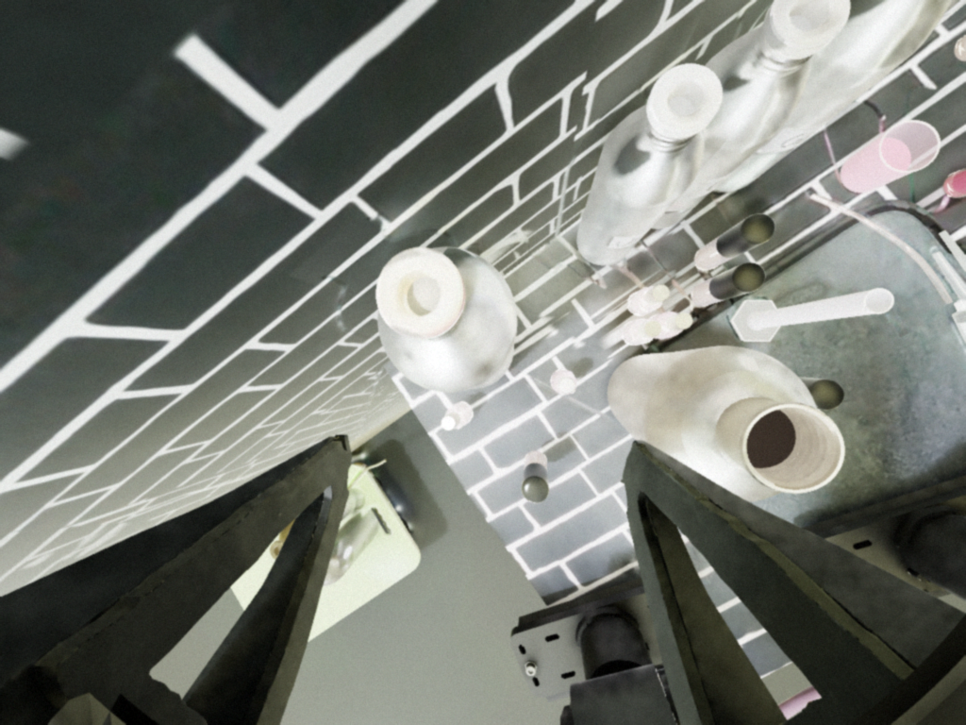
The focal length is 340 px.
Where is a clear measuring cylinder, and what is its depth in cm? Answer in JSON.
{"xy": [754, 313], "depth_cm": 35.2}
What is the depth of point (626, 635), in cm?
31.8
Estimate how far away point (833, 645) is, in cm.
4.1
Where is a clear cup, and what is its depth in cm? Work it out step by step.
Pixel: (899, 161)
Edge pixels: (879, 137), (899, 177)
Apparent size = sqrt((899 - 879)^2 + (177 - 137)^2) = 45 px
True size ≈ 4.1 cm
Depth = focal length * true size / apparent size = 340 * 4.1 / 45 = 31.0 cm
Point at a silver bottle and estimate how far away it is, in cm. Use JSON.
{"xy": [645, 185], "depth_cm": 21.4}
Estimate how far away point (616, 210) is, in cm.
24.8
